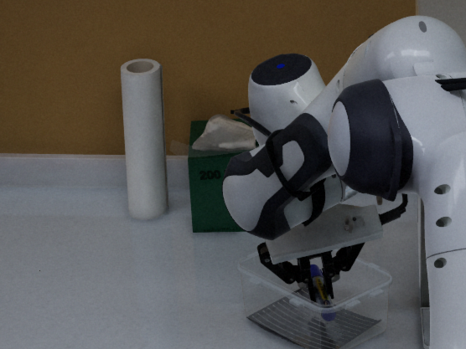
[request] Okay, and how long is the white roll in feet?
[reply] close to 0.7 feet
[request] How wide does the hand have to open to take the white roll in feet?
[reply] I'd estimate 0.2 feet.
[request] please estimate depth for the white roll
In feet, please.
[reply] That's 8.5 feet.
